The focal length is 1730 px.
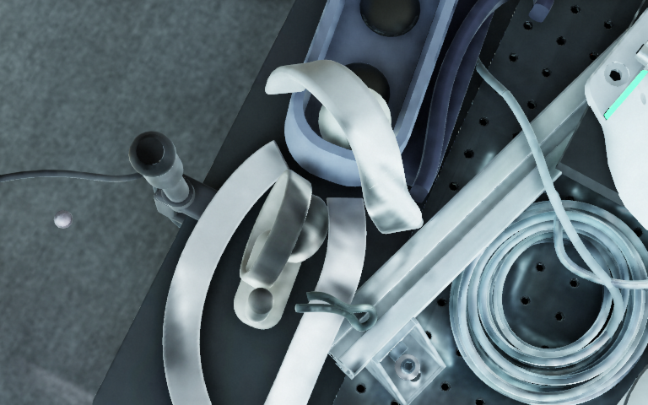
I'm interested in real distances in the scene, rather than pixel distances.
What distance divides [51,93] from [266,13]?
0.894 ft

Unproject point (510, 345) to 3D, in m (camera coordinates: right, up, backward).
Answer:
(0.124, -0.095, -1.145)

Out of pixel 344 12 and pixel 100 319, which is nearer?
pixel 344 12

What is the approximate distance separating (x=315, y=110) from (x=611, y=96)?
0.196 metres

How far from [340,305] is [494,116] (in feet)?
0.611

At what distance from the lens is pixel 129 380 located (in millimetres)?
1162

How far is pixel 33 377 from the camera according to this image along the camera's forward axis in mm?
1981

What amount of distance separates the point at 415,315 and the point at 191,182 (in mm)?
180

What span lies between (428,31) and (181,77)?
35.63 inches

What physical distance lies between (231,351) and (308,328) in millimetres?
78

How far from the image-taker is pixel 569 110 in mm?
1160

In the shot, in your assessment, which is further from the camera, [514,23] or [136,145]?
[514,23]

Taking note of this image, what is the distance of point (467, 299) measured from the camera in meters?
1.162

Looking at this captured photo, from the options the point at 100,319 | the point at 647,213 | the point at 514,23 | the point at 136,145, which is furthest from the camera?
the point at 100,319

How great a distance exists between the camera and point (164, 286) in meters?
1.175

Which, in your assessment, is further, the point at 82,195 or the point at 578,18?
the point at 82,195

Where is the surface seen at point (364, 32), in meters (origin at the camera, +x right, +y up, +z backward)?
(0.028, 0.116, -1.180)

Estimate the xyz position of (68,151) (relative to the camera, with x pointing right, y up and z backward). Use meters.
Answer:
(-0.299, 0.060, -2.032)

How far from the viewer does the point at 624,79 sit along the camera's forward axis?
3.740 feet

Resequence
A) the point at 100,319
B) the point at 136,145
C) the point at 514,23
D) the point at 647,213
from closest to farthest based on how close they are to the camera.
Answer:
1. the point at 136,145
2. the point at 647,213
3. the point at 514,23
4. the point at 100,319

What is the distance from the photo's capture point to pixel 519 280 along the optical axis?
3.855 ft

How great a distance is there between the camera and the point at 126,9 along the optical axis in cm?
206.8

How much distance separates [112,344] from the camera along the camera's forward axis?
1992 mm
